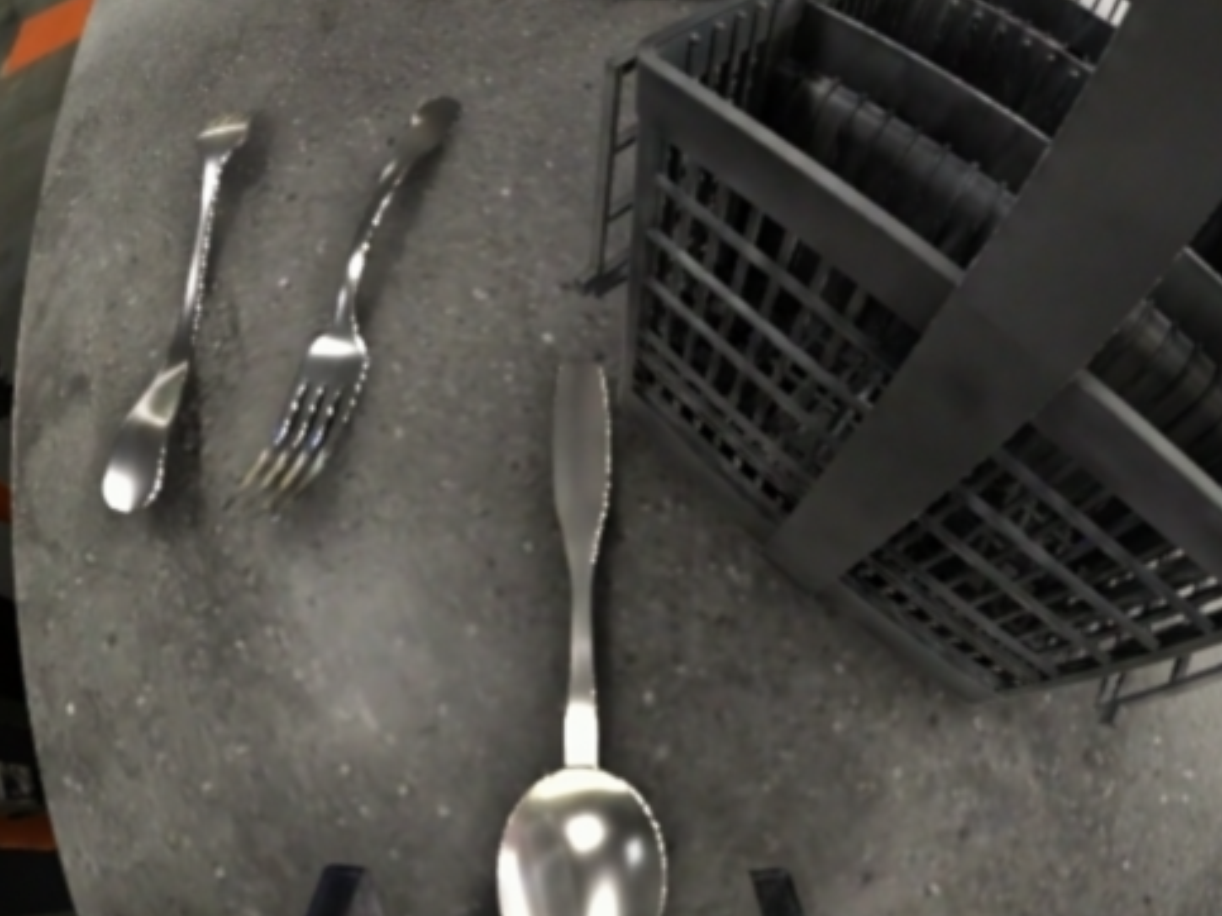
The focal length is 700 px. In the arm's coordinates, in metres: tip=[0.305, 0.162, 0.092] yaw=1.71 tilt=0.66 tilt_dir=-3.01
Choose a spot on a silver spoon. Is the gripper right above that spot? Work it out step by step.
Silver spoon: pixel (573, 848)
Where the gripper would land: (560, 853)
Error right in the image: about 0.003 m
Error up in the image: about 0.001 m
Image right, in the arm's axes = (cos(yaw), sin(yaw)) = (cos(1.71), sin(1.71)) = (-0.139, 0.990)
Image up, in the arm's axes = (-sin(yaw), cos(yaw)) = (-0.990, -0.139)
Move = error right * image right + error up * image up = 0.003 * (-0.139, 0.990) + 0.001 * (-0.990, -0.139) = (-0.001, 0.003) m
Goal = tip + move = (0.305, 0.162) + (-0.001, 0.003) = (0.304, 0.165) m
Length of the move = sqrt((-0.001)^2 + 0.003^2) = 0.003 m
Lined up (within 0.02 m)? 0.003 < 0.02, so yes
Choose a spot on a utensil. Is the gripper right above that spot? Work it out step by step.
Utensil: pixel (332, 358)
Where the gripper would land: (560, 853)
Error right in the image: about -0.072 m
Error up in the image: about 0.138 m
Image right, in the arm's axes = (cos(yaw), sin(yaw)) = (cos(1.71), sin(1.71)) = (-0.139, 0.990)
Image up, in the arm's axes = (-sin(yaw), cos(yaw)) = (-0.990, -0.139)
Move = error right * image right + error up * image up = -0.072 * (-0.139, 0.990) + 0.138 * (-0.990, -0.139) = (-0.127, -0.090) m
Goal = tip + move = (0.305, 0.162) + (-0.127, -0.090) = (0.178, 0.072) m
Length of the move = sqrt((-0.127)^2 + (-0.090)^2) = 0.156 m
Lined up (within 0.02 m)? 0.156 >= 0.02, so no
